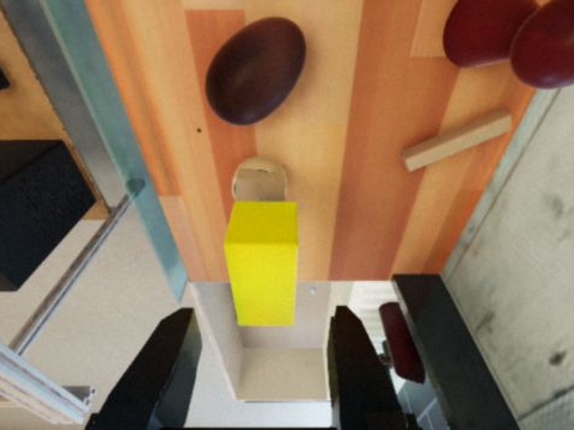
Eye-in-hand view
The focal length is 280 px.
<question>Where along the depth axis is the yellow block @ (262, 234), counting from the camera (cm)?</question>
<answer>11.1 cm.</answer>
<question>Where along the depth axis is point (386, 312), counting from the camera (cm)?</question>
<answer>29.6 cm.</answer>
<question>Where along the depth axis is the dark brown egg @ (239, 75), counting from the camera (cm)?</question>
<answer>12.7 cm.</answer>
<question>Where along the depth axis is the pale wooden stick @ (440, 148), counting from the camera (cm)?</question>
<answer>17.7 cm.</answer>
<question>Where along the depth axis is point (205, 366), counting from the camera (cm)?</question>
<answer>166.1 cm.</answer>
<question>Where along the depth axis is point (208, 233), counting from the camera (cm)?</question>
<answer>24.1 cm.</answer>
